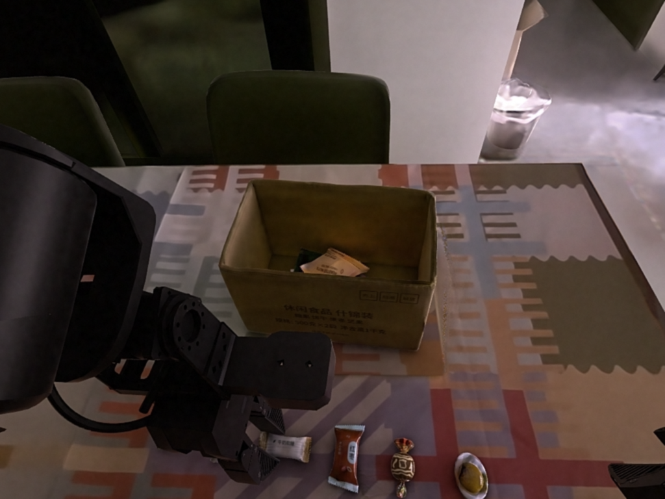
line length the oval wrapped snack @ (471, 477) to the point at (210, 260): 18.0 inches
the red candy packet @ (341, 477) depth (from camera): 17.0 inches
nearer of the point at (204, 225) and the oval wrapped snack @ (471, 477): the oval wrapped snack @ (471, 477)
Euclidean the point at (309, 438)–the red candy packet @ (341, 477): 2.1 inches
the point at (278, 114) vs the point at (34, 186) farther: the point at (278, 114)
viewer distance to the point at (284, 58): 57.5 inches
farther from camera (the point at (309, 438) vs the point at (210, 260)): the point at (210, 260)
